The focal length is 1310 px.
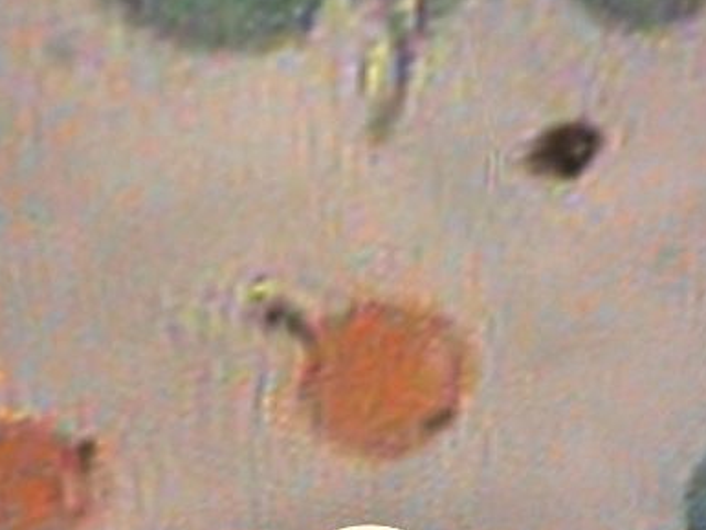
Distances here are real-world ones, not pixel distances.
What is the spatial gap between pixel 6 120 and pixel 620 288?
0.08 m

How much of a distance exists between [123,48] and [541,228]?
0.188 feet

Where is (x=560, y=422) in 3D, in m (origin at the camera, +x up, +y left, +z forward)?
(-0.022, -0.029, 0.181)

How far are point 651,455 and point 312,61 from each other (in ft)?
0.24

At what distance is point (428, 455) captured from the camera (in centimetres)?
18.3

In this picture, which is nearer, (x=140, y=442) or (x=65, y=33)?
(x=65, y=33)

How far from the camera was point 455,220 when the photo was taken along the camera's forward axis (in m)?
0.17

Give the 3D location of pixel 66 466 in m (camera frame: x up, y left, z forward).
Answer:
(-0.029, 0.041, 0.185)

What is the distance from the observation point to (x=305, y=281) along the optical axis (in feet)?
0.56

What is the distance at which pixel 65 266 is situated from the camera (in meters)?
0.17

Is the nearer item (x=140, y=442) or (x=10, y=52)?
(x=10, y=52)

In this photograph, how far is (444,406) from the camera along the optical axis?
18.0 cm

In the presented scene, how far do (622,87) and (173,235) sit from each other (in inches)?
2.36

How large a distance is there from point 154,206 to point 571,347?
58 mm

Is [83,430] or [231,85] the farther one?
[83,430]

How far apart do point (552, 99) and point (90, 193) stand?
6.0 cm

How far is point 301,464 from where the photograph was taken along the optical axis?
0.603 feet

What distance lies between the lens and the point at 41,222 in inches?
6.67

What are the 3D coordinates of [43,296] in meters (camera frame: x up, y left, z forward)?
(-0.004, 0.041, 0.174)

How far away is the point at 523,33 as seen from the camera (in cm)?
15.9

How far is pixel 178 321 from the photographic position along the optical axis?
175mm
